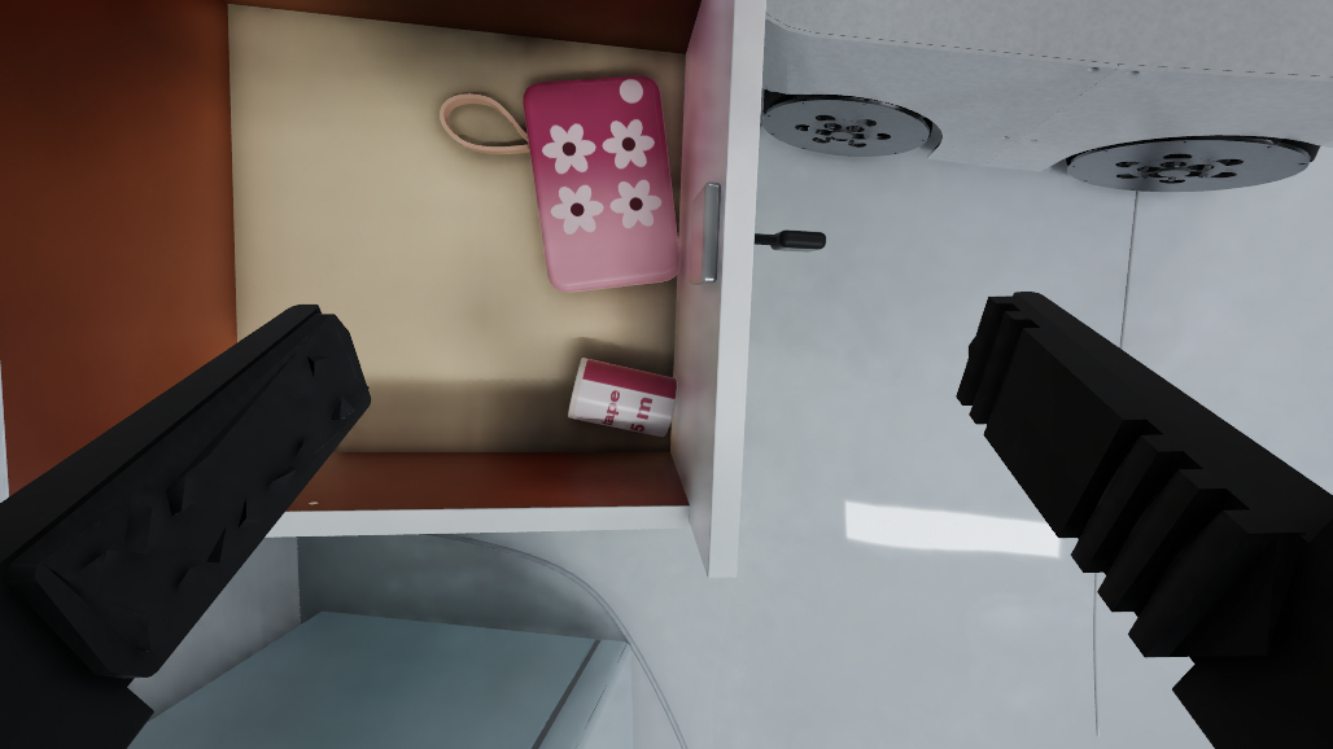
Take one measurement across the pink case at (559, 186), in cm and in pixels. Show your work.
True size: about 12.8 cm
Edges: (547, 81), (572, 292)
Apparent size = sqrt((572 - 547)^2 + (292 - 81)^2) = 212 px
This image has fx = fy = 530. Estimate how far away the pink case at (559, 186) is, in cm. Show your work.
Distance = focal length * true size / apparent size = 530 * 12.8 / 212 = 32.0 cm
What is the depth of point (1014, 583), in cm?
70.6
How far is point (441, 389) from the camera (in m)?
0.353
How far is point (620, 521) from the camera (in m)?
0.275
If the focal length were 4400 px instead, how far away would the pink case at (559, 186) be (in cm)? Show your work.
Distance = focal length * true size / apparent size = 4400 * 12.8 / 212 = 265.7 cm
